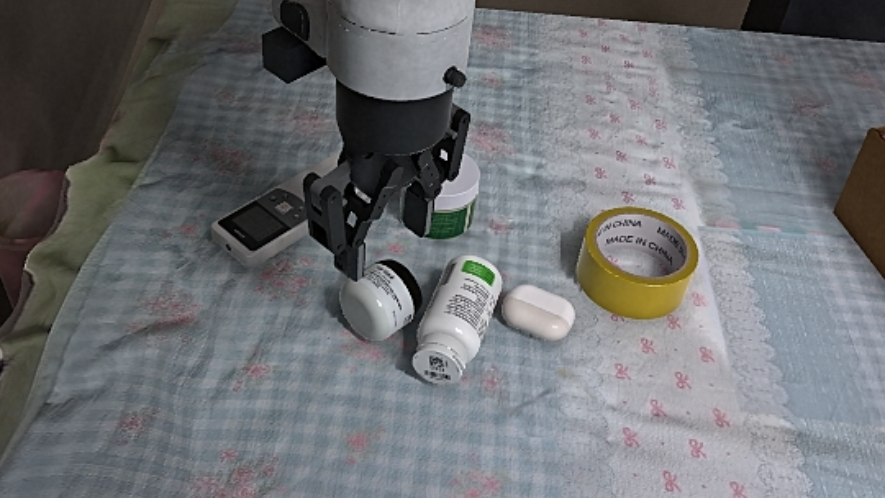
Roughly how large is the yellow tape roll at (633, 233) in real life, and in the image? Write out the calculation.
Actual span ≈ 8.9 cm
Edge pixels: (582, 248), (691, 278)
Span in pixels = √((691 − 582)² + (278 − 248)²) = 113 px
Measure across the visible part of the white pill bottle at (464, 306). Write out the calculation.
Actual span ≈ 4.9 cm
Edge pixels: (432, 293), (491, 317)
Span in pixels = √((491 − 432)² + (317 − 293)²) = 64 px
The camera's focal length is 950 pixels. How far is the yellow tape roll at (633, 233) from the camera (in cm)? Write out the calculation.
Distance from the camera = focal length × actual span ÷ span in pixels = 950 × 8.9 ÷ 113 = 74.8 cm
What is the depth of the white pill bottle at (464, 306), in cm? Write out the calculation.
Distance from the camera = focal length × actual span ÷ span in pixels = 950 × 4.9 ÷ 64 = 72.7 cm
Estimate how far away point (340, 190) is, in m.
0.615
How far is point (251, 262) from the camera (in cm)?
79.0
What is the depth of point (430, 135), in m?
0.595
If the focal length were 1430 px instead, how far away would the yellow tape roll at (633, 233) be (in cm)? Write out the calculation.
Distance from the camera = focal length × actual span ÷ span in pixels = 1430 × 8.9 ÷ 113 = 112.6 cm
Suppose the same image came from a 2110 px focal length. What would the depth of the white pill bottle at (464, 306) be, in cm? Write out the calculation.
Distance from the camera = focal length × actual span ÷ span in pixels = 2110 × 4.9 ÷ 64 = 161.5 cm
